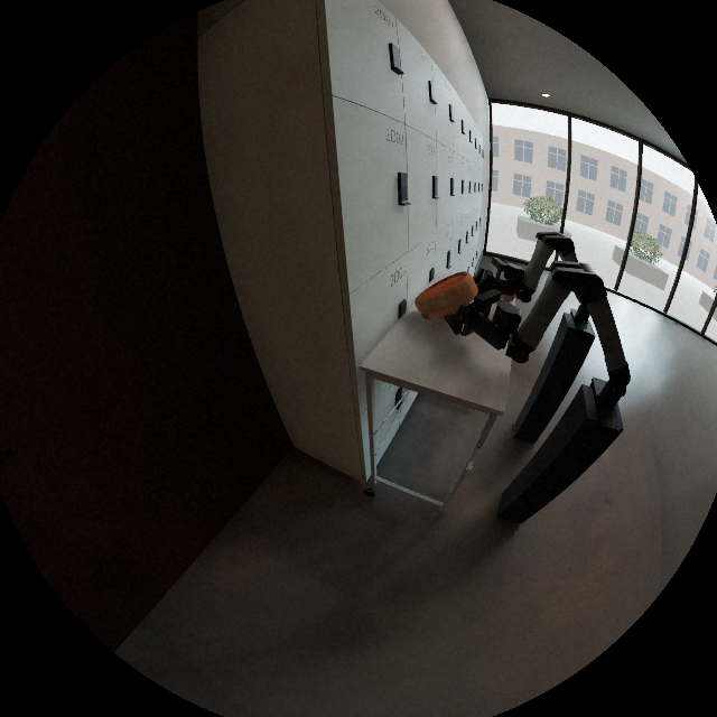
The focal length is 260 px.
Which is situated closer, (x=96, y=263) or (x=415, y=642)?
(x=96, y=263)

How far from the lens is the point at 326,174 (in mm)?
428

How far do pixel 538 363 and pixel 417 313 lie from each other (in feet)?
4.908

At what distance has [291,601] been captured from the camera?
0.738 metres

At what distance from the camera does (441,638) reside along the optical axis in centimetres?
57.0

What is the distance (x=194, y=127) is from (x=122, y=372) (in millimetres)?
726

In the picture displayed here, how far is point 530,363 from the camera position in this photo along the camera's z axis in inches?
69.94

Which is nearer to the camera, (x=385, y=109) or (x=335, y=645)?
(x=385, y=109)

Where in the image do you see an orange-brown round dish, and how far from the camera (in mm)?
(428, 301), 775 mm

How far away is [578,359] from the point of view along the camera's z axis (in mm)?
860

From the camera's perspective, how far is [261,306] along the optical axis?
2.560 ft

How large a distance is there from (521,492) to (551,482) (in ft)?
0.505

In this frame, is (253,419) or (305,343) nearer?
(305,343)

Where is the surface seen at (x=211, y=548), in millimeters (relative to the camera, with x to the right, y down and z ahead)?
(-708, 912, 895)

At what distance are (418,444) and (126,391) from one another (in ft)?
4.354

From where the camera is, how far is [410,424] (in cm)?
146.3

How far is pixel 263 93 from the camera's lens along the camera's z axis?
1.128 feet

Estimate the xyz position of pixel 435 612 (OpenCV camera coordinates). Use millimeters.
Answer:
(306, 1011, 670)
